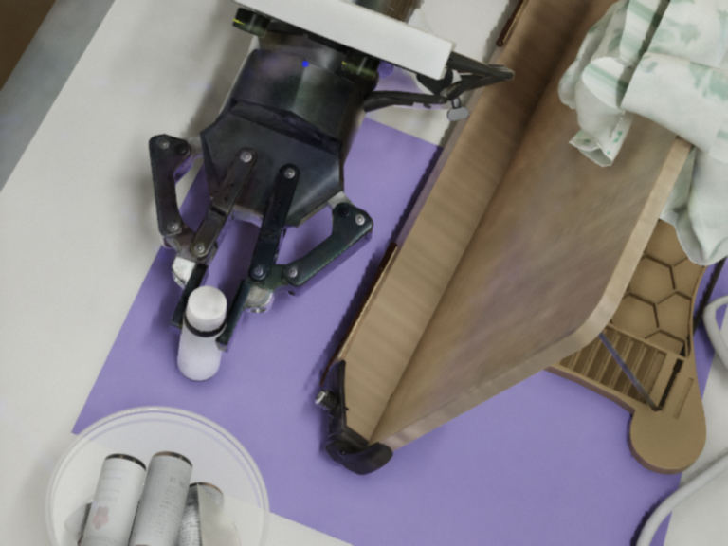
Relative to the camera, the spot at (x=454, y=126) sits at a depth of 1.66 m.
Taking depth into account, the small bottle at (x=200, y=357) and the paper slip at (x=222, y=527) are 0.11 m apart.
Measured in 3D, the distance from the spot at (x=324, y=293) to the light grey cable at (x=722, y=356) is 0.23 m.
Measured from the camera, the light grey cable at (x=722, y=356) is 1.58 m away.
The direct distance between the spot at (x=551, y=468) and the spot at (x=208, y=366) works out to 0.20 m.
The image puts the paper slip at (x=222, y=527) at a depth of 1.46 m.
